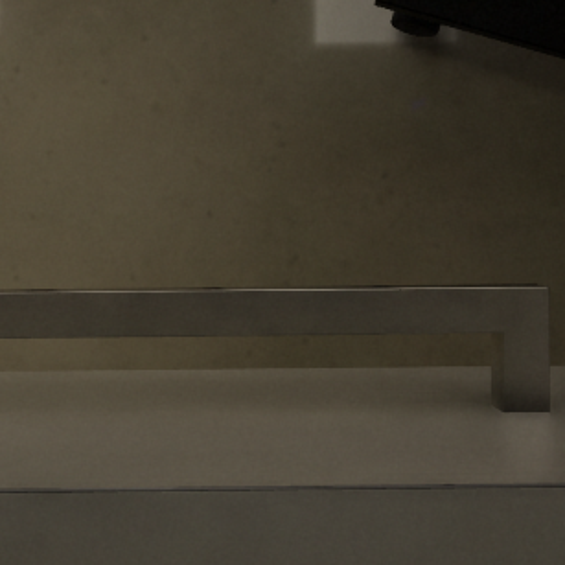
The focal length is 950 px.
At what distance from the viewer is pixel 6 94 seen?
96.8cm

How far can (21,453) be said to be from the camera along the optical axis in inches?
7.85

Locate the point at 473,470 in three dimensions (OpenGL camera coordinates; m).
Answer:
(0.037, -0.036, -0.186)

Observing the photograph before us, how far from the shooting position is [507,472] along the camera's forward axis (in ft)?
0.60

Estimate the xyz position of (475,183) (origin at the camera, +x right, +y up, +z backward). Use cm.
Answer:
(19.9, 10.3, -99.6)

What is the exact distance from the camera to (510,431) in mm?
222

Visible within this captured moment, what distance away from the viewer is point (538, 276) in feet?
3.29

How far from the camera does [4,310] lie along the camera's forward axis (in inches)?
9.39

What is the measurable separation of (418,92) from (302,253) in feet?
0.67

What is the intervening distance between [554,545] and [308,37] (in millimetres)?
859

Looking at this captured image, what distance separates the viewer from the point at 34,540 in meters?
0.17

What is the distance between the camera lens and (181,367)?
3.248 feet

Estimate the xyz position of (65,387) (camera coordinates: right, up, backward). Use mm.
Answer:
(-67, -32, -289)

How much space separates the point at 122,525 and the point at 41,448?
41 mm

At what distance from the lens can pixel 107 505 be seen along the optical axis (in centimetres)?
17.2
